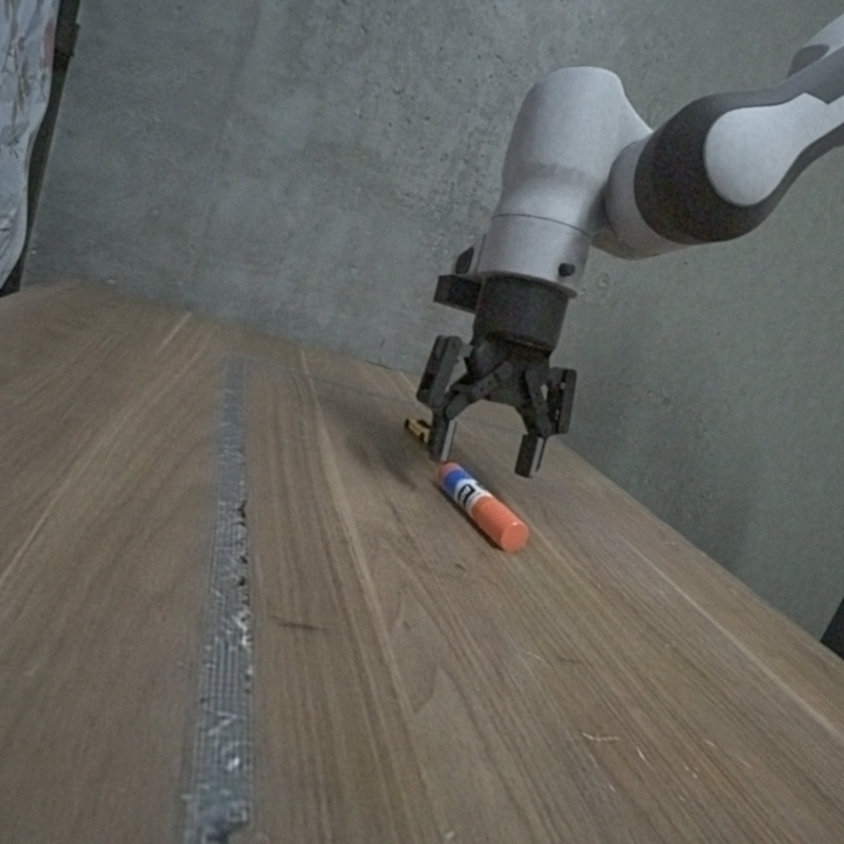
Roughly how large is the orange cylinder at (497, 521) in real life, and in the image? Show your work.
True size ≈ 4.3 cm
Opposite edges: (482, 507), (523, 545)
Size in pixels = sqrt((523 - 482)^2 + (545 - 507)^2) = 56 px
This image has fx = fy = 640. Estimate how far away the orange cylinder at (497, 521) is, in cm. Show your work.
Depth = focal length * true size / size in pixels = 640 * 4.3 / 56 = 49.1 cm
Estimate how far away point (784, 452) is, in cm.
135.0
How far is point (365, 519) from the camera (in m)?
0.451
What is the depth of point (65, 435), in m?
0.422
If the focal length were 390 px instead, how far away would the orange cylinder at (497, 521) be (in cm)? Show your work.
Depth = focal length * true size / size in pixels = 390 * 4.3 / 56 = 29.9 cm
